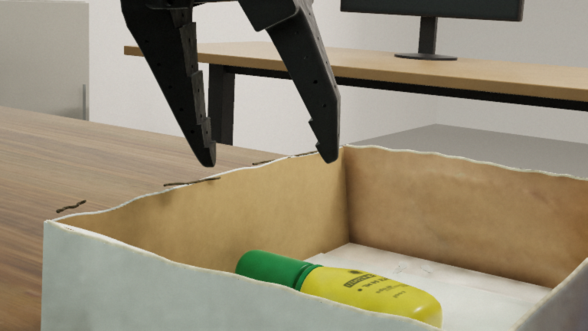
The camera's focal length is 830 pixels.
What depth does the camera see point <174, 152> at (metres)?
about 0.769 m
Which of point <537, 79> or point <326, 61> is the shorter distance from the camera?
point <326, 61>
Point <507, 258> is how far from the camera (metres)?
about 0.435 m
